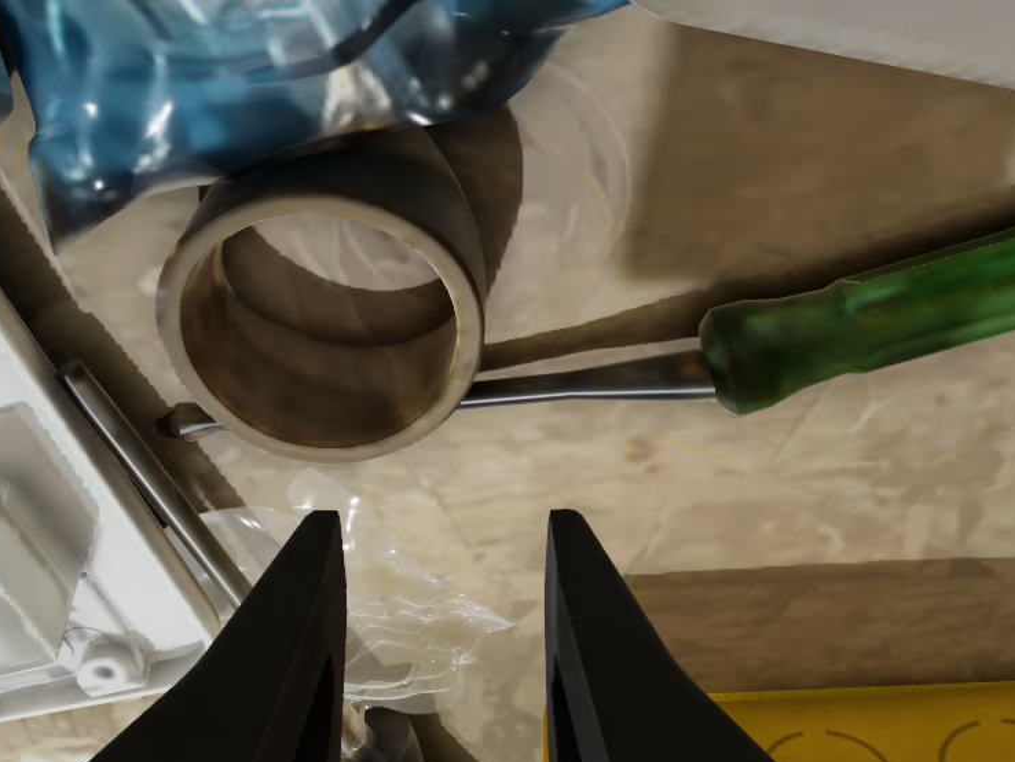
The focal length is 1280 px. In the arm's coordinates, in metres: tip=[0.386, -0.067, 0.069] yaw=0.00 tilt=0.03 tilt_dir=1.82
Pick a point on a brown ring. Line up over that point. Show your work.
Brown ring: pixel (373, 414)
Spot straight below the gripper: (454, 251)
Offset right in the picture ~ -0.012 m
Offset up in the picture ~ -0.018 m
Picture right, in the arm's axes = (cos(yaw), sin(yaw)) = (cos(0.00), sin(0.00)) = (1.000, 0.000)
Picture up, in the arm's axes = (-sin(yaw), cos(yaw)) = (0.000, 1.000)
Move = offset right * picture right + offset up * picture up = -0.012 * (1.000, 0.000) + (-0.018) * (0.000, 1.000) = (-0.012, -0.018) m
New position = tip + move = (0.386, -0.067) + (-0.012, -0.018) = (0.374, -0.085) m
Length of the move = sqrt((-0.012)**2 + (-0.018)**2) = 0.022 m
Lined up already (within 0.02 m)? 0.022 >= 0.02, so no
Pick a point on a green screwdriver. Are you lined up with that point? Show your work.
Green screwdriver: pixel (752, 351)
Spot straight below the gripper: (454, 251)
Offset right in the picture ~ 0.041 m
Offset up in the picture ~ -0.008 m
Picture right, in the arm's axes = (cos(yaw), sin(yaw)) = (cos(0.00), sin(0.00)) = (1.000, 0.000)
Picture up, in the arm's axes = (-sin(yaw), cos(yaw)) = (0.000, 1.000)
Move = offset right * picture right + offset up * picture up = 0.041 * (1.000, 0.000) + (-0.008) * (0.000, 1.000) = (0.041, -0.008) m
New position = tip + move = (0.386, -0.067) + (0.041, -0.008) = (0.427, -0.075) m
Length of the move = sqrt(0.041**2 + (-0.008)**2) = 0.042 m
Lined up (within 0.02 m)? 0.042 >= 0.02, so no
